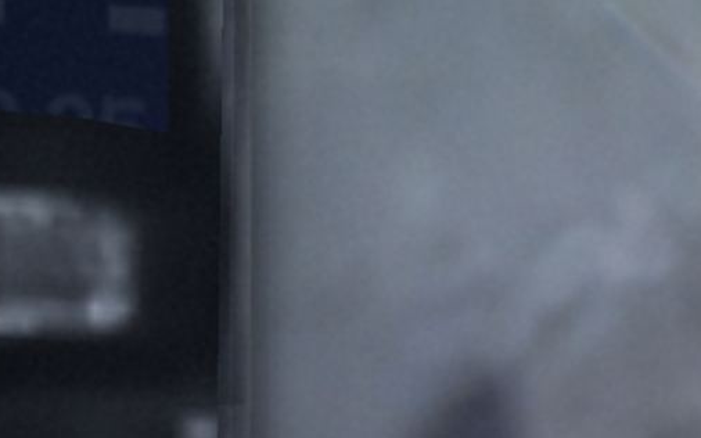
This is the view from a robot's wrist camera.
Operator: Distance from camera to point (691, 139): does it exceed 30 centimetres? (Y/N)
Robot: N
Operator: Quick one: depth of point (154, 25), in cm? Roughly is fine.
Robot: I'd say 10 centimetres.
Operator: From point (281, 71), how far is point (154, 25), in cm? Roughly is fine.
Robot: 2 centimetres
